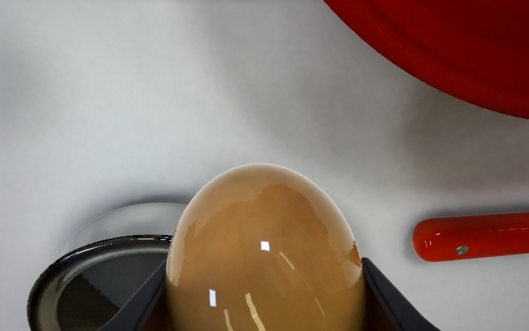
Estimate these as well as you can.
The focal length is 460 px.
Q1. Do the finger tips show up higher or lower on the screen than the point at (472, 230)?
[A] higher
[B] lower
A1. B

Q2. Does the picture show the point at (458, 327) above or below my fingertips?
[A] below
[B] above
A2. A

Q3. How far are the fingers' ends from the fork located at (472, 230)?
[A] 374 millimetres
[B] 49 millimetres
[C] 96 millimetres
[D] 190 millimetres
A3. C

